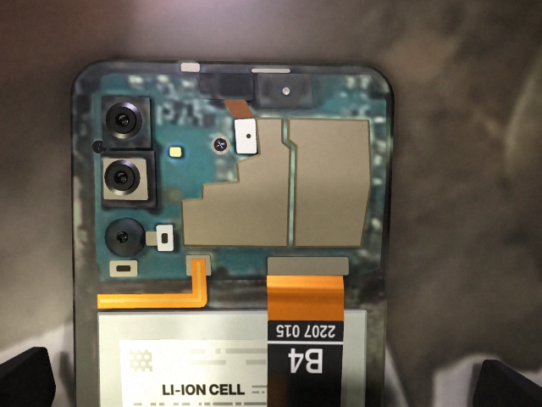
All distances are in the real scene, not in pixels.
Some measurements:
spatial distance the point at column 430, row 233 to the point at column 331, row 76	4.4 centimetres
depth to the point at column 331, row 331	10.6 centimetres
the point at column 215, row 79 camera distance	10.3 centimetres
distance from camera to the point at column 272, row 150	10.4 centimetres
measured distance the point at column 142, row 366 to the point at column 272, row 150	5.8 centimetres
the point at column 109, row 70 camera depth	10.4 centimetres
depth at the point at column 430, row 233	11.2 centimetres
